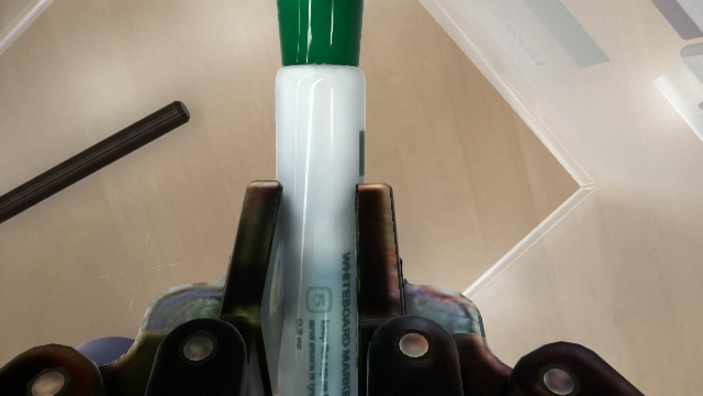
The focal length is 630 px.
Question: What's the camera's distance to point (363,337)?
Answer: Approx. 0.095m

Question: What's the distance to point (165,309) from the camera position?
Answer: Approx. 0.099m

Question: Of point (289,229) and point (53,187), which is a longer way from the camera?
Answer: Point (53,187)

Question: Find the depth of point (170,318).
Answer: Approx. 0.097m

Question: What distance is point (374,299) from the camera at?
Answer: Approx. 0.096m

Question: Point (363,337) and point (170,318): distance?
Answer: Approx. 0.030m

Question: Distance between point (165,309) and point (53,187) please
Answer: Approx. 0.196m

